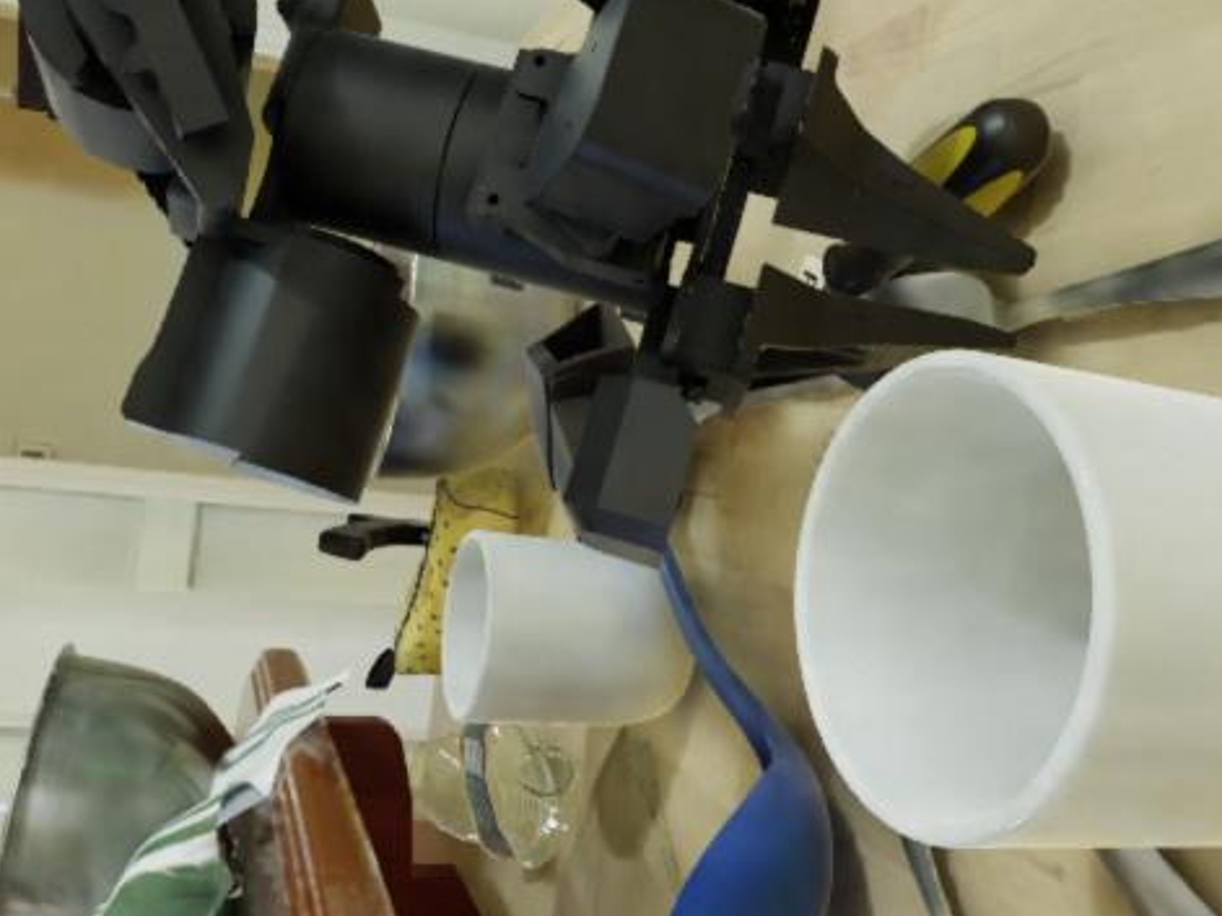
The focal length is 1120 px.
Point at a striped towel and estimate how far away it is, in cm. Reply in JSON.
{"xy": [193, 852], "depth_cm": 56.0}
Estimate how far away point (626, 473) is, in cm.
26.8
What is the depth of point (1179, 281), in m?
0.259
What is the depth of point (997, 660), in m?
0.235
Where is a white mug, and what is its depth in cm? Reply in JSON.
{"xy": [1036, 701], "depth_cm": 23.2}
